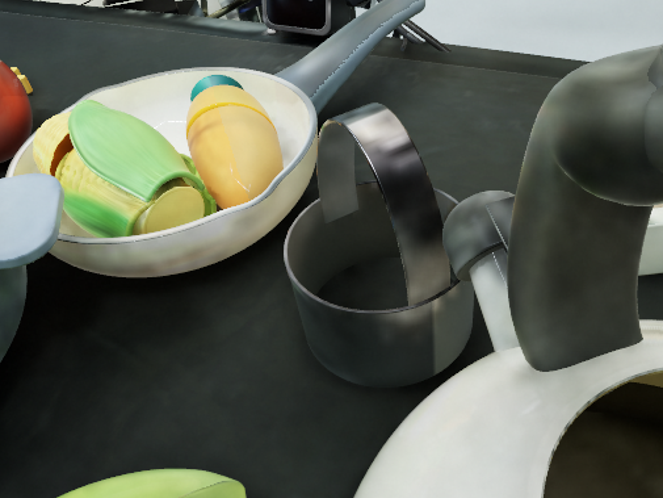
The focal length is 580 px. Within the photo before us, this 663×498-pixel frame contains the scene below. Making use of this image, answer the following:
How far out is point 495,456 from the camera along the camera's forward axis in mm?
82

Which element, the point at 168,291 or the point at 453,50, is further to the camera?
the point at 453,50

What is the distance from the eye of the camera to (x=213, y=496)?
0.124 m

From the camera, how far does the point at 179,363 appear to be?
7.37 inches

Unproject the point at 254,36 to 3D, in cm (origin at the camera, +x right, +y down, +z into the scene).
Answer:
(-4.8, -13.1, 36.3)

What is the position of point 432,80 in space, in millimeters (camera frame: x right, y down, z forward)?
(51, -85, 294)

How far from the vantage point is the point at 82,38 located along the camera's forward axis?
0.392m

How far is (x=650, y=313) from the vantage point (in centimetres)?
17.6

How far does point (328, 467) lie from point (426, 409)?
5.8 cm

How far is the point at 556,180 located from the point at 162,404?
141 millimetres

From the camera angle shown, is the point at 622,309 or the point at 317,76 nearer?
the point at 622,309

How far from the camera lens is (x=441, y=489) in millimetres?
85

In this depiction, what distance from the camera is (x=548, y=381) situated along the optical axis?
9.0 cm

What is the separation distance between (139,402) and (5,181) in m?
0.077

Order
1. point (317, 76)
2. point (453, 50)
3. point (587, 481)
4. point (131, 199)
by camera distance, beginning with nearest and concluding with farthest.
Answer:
point (587, 481)
point (131, 199)
point (317, 76)
point (453, 50)

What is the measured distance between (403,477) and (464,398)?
0.017 m

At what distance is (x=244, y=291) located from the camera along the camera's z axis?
20.6 cm

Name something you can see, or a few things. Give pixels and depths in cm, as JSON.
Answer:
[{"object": "dark metallic round container", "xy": [384, 227], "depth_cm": 19.7}, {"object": "green toy", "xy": [122, 138], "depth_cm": 20.1}, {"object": "toy carrot", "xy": [231, 93], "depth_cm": 23.2}]
